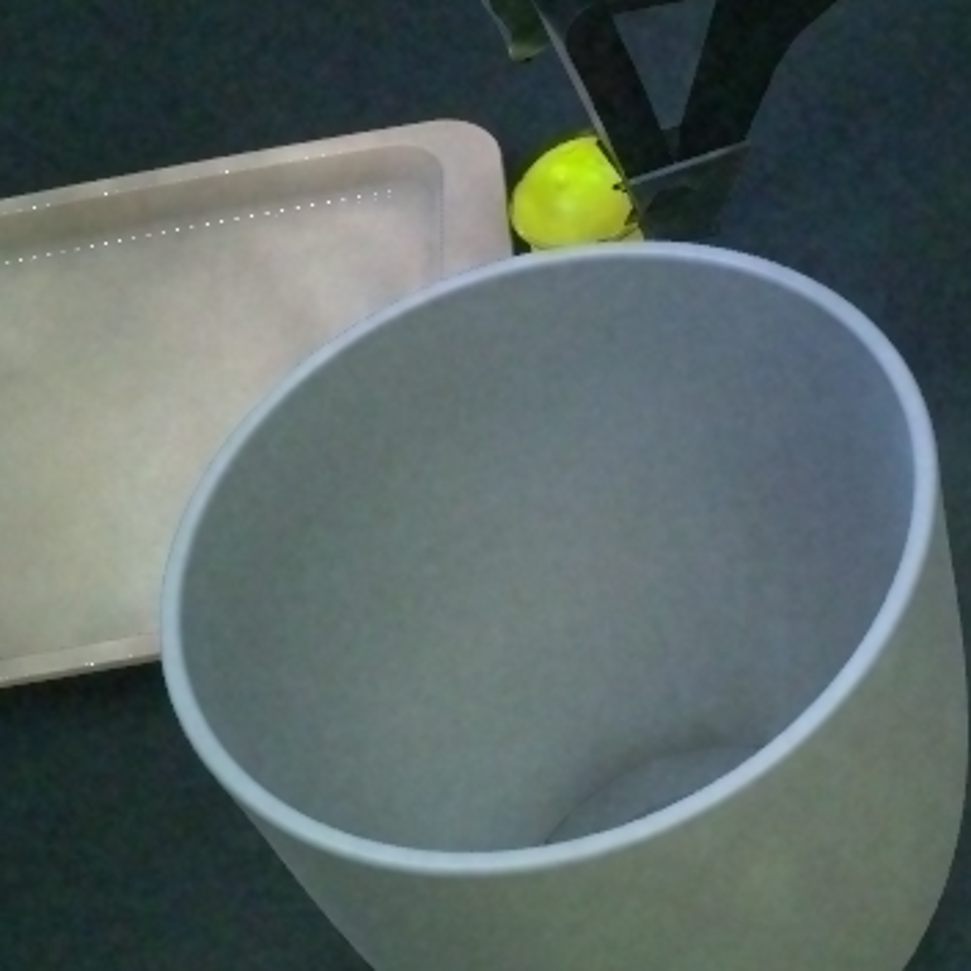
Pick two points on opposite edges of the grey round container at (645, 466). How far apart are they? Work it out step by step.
Physical span ≈ 12.5 cm
Edge pixels: (160, 606), (957, 606)
Span in the image = 957 - 160 = 797 px
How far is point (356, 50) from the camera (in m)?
0.726
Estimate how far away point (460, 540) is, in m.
0.521
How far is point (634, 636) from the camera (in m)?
0.542
